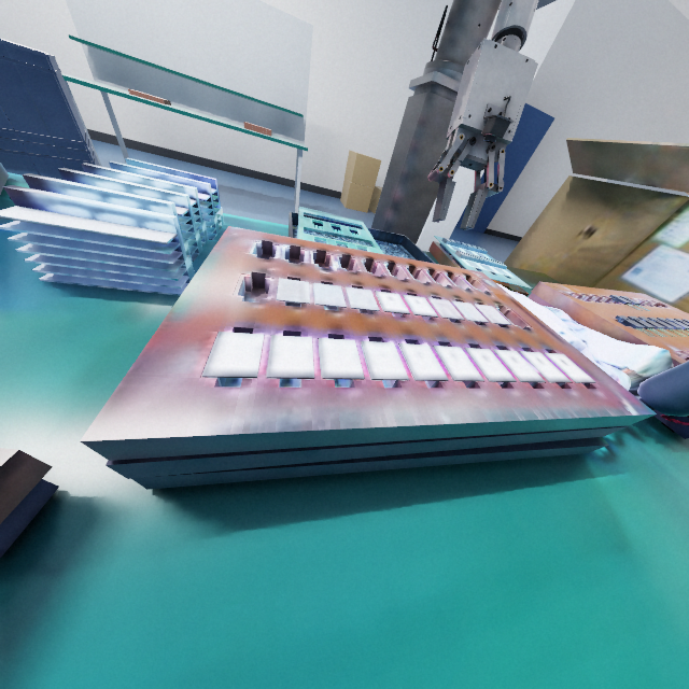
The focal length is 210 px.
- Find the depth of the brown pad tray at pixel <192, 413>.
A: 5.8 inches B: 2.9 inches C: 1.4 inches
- B
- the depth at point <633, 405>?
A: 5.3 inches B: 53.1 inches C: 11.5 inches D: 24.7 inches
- A
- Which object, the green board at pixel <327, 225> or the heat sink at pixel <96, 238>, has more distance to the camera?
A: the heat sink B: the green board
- B
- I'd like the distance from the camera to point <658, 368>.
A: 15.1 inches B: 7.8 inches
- B
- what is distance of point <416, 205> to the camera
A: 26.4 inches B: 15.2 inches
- A
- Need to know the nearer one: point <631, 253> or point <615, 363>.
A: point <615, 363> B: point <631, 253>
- A
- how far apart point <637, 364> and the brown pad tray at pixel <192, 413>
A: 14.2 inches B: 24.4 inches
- A
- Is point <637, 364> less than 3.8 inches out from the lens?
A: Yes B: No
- B
